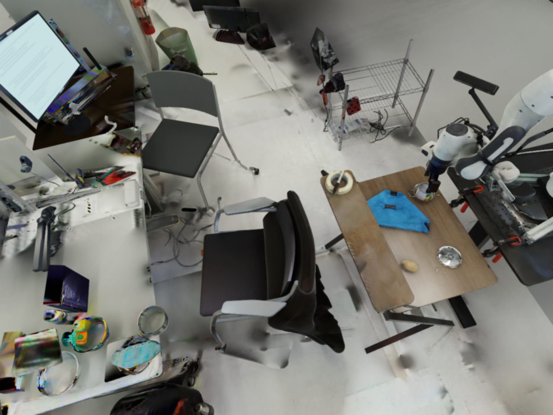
- the camera and the blue cloth located at (387, 204) more than 3.1 feet apart? (yes/no)
- Yes
- Length of the straight line joining the blue cloth located at (387, 204) and the silver pot lid located at (452, 258) (feet)? No need to be exact.
- Approximately 1 foot.
- What is the true 3D distance from point (393, 310) to point (477, 153) (feet)? No need to be exact.
- 2 feet or so.
- Q: distance between point (162, 127) and point (551, 149) (feet)? No need to be exact.
- roughly 7 feet
- What's the camera depth reading for the silver pot lid located at (452, 258) (feet)? No need to be exact.
- It's 5 feet away.
- What's the camera's distance to point (551, 149) (feet)? No need to be exact.
- Roughly 5 feet.
- At what distance from the camera does point (525, 104) appear (feet)? No need to be exact.
- Estimated at 3 feet.
